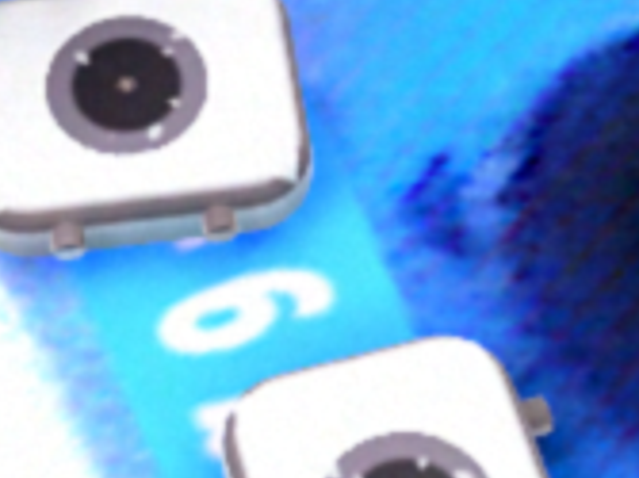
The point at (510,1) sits 305 millimetres from the camera.
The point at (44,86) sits 281 millimetres from the camera.
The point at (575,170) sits 292 millimetres from the camera.
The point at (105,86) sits 281 millimetres from the camera.
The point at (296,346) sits 277 millimetres from the camera.
